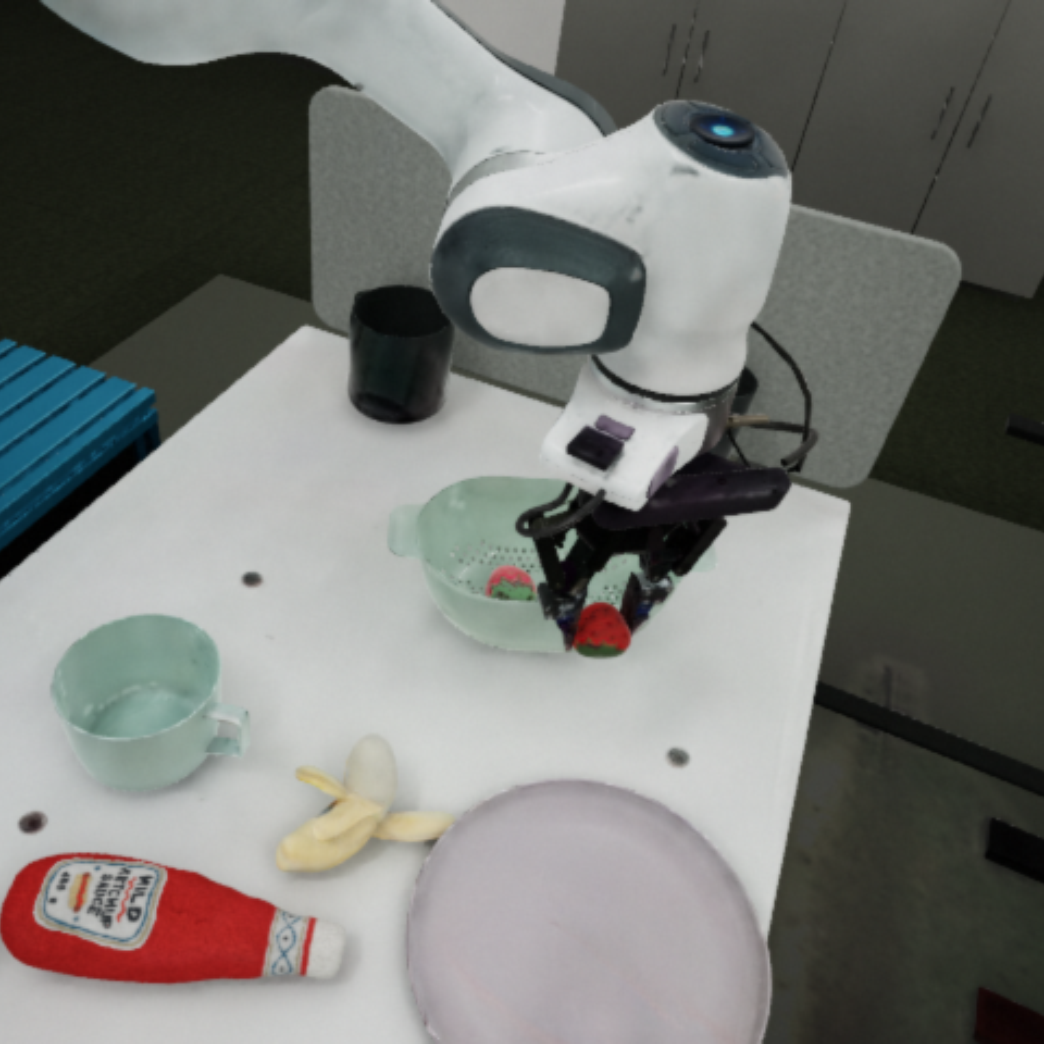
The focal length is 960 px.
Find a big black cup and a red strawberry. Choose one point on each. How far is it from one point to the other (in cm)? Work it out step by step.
Big black cup: at (381, 344), depth ≈ 110.1 cm
Red strawberry: at (612, 634), depth ≈ 71.4 cm
Difference in the image plane ≈ 36.1 cm
Depth difference = 110.1 - 71.4 = 38.7 cm
Total distance = √(difference in the image plane² + depth difference²) = √(36.1² + 38.7²) = 52.9 cm
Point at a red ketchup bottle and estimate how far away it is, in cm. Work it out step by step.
Location: (109, 897)
Opposite edges: (2, 906), (345, 940)
Size in pixels = √((345 - 2)² + (940 - 906)²) = 345 px
True size ≈ 22.5 cm
Distance = focal length · true size / size in pixels = 960 · 22.5 / 345 = 62.6 cm
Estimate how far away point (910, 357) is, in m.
1.051
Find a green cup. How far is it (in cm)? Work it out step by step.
Location: (120, 716)
Opposite edges: (115, 620), (179, 780)
Size in pixels = √((179 - 115)² + (780 - 620)²) = 172 px
True size ≈ 14.2 cm
Distance = focal length · true size / size in pixels = 960 · 14.2 / 172 = 79.3 cm
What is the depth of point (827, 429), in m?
1.139
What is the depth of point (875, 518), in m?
2.090
